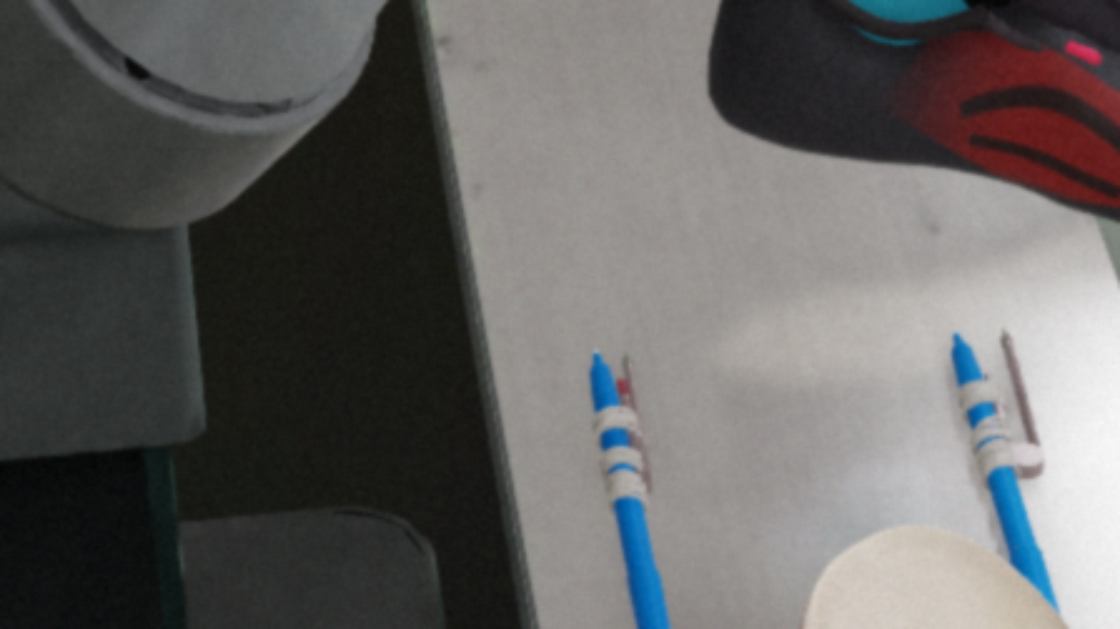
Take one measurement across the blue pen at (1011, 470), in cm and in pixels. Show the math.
Real size: about 2.3 cm
Edges: (982, 479), (1044, 461)
Size in the image = sqrt((1044 - 982)^2 + (479 - 461)^2) = 65 px
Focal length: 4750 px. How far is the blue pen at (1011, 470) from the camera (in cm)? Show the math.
Distance = focal length * real size / size in the image = 4750 * 2.3 / 65 = 168.1 cm
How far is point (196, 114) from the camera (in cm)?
122.9
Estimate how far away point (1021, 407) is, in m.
1.684
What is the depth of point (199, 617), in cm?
237.8
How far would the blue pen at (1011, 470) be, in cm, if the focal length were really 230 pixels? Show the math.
Distance = focal length * real size / size in the image = 230 * 2.3 / 65 = 8.1 cm
